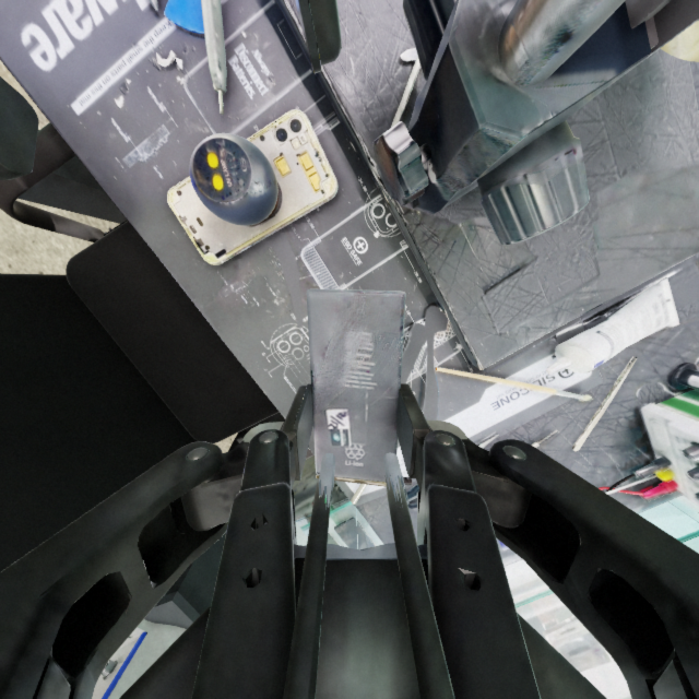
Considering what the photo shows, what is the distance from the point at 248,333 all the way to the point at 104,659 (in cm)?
24.9

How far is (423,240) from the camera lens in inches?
8.98

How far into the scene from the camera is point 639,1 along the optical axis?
3.43 inches

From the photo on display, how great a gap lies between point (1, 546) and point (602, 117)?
0.798m

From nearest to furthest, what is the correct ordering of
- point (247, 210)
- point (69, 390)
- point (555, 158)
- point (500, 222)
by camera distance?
point (555, 158) → point (500, 222) → point (247, 210) → point (69, 390)

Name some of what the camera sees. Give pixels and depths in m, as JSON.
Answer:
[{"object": "white glue tube", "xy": [655, 310], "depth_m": 0.264}, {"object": "dark rounded uv lamp", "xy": [245, 184], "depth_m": 0.184}, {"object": "dark grey phone battery", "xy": [370, 353], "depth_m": 0.107}, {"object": "thin wooden stick", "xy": [529, 386], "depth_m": 0.287}]

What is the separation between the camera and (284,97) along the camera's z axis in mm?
220

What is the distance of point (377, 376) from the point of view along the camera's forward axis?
0.359 ft

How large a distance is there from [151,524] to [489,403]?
0.327 metres

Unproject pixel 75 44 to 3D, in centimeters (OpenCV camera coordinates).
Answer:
(-23.0, -25.6, 20.9)

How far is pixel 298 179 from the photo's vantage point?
0.753 feet

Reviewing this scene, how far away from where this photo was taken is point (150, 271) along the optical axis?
0.537 metres

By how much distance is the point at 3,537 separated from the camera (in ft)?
1.060

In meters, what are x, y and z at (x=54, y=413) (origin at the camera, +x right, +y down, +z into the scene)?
(-0.505, 0.109, 0.425)

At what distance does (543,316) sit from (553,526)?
242 mm

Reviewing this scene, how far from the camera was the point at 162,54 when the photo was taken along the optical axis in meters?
0.211

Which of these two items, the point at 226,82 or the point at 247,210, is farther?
the point at 226,82

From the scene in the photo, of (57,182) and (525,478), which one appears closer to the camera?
(525,478)
